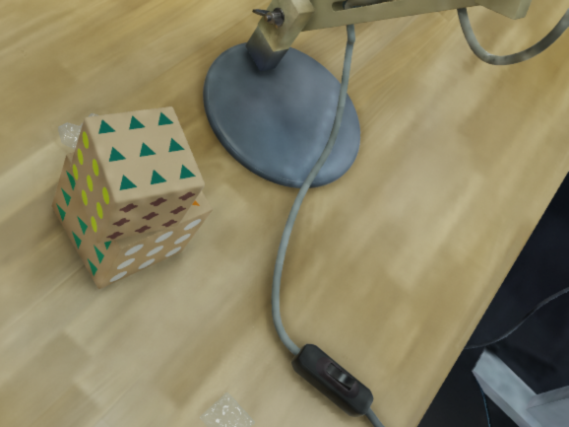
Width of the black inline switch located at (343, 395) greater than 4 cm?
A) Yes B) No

B) No

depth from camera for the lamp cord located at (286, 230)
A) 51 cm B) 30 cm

A) 51 cm

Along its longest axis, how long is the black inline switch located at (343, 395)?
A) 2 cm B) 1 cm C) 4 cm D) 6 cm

D) 6 cm

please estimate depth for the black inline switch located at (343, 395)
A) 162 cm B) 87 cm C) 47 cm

C) 47 cm

